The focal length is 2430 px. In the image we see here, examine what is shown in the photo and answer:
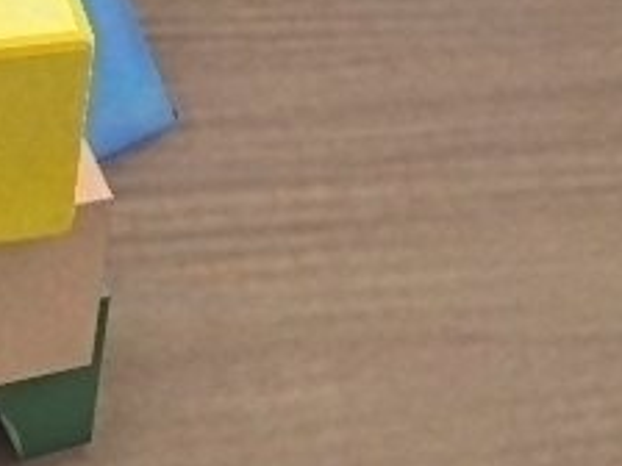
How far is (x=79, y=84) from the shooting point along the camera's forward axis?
252mm

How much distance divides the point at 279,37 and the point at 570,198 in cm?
5.4

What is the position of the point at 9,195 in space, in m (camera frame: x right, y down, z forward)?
(-0.033, -0.004, 0.261)

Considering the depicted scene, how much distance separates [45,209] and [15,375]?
0.112ft

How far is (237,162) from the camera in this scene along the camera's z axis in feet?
1.21

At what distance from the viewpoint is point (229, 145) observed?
370 mm

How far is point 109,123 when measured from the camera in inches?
14.28

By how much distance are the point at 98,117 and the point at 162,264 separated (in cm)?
2.6

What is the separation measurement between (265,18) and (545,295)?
0.07 metres

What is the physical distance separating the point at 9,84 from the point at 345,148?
5.10 inches

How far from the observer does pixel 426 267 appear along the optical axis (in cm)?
35.8

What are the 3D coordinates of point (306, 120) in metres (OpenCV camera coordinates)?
(-0.001, -0.017, 0.376)

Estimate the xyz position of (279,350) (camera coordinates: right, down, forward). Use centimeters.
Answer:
(-0.5, 1.7, 34.3)

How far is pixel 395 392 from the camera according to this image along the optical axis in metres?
0.34

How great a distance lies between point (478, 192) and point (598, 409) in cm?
4.3

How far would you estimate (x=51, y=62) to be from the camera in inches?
9.78

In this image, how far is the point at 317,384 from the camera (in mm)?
340

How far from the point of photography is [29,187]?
26.1cm
